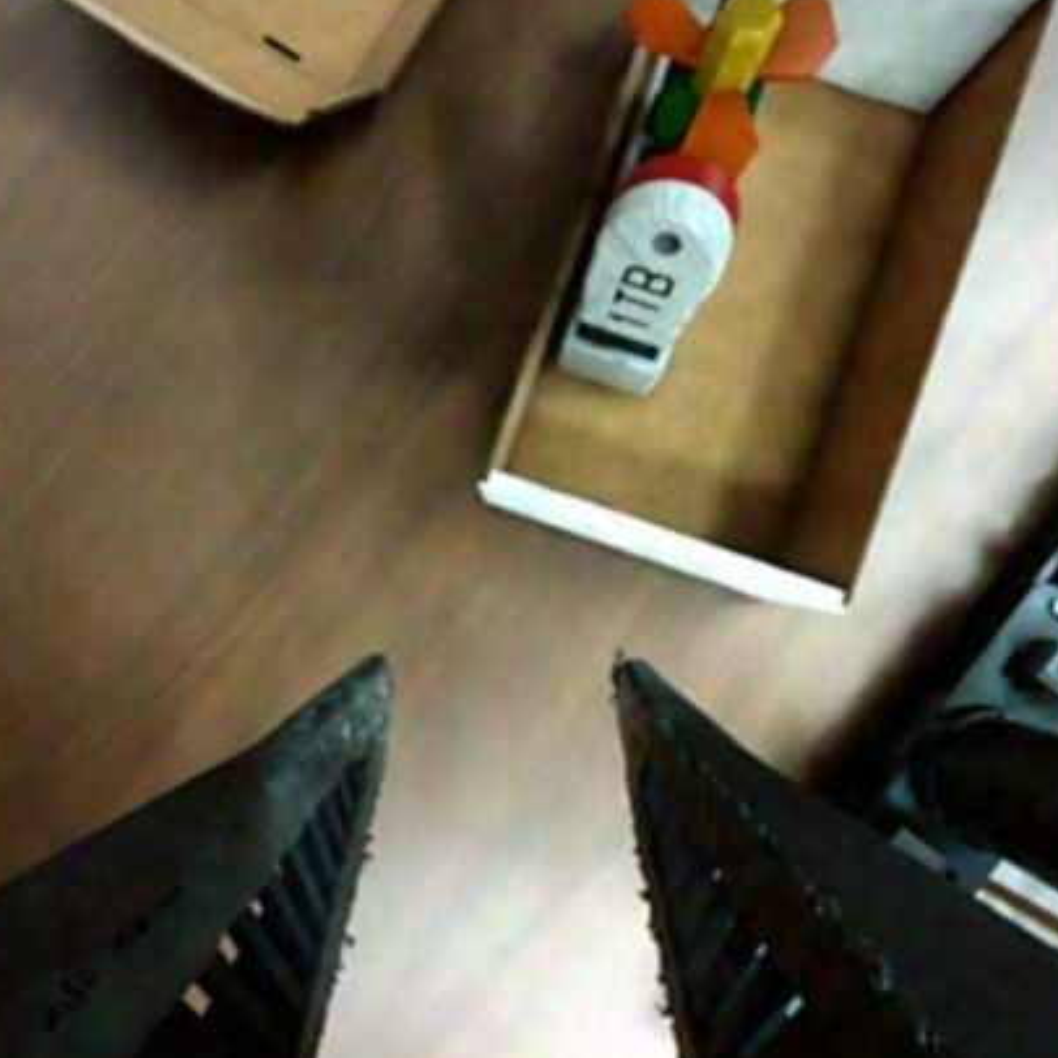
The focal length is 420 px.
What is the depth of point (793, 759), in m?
0.242
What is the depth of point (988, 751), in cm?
18.8
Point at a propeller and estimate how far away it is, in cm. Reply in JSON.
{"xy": [738, 53], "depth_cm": 13.2}
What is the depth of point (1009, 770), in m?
0.178
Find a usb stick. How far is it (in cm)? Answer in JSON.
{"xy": [673, 207], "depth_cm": 13.0}
